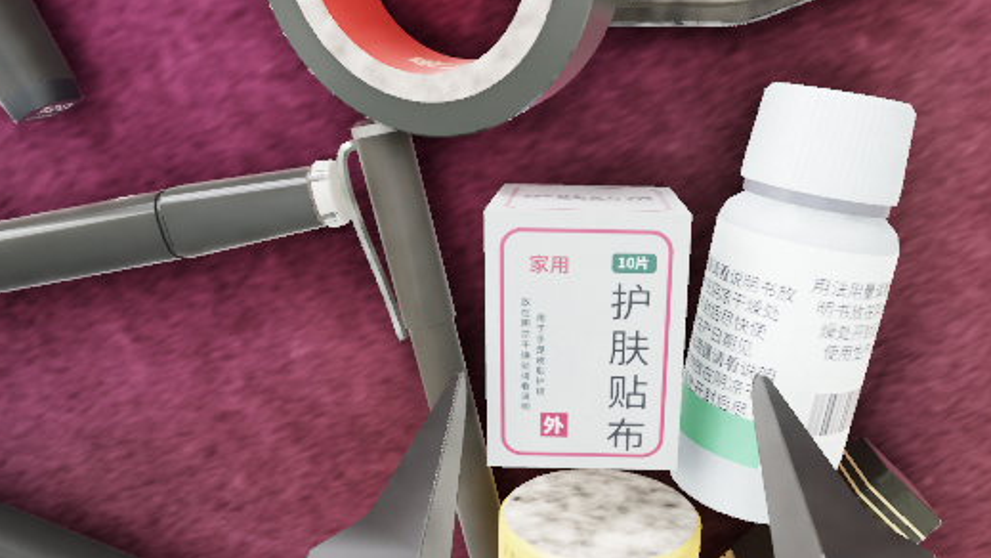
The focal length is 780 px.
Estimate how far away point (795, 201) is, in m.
0.133
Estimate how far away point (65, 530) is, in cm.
17.7
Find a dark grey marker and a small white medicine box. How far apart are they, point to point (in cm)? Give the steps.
Dark grey marker: at (16, 534), depth ≈ 17.0 cm
Small white medicine box: at (568, 360), depth ≈ 13.3 cm
Difference across the image ≈ 12.8 cm
Depth difference = 17.0 - 13.3 = 3.7 cm
Total distance = √(difference across the image² + depth difference²) = √(12.8² + 3.7²) = 13.3 cm
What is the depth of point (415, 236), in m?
0.153
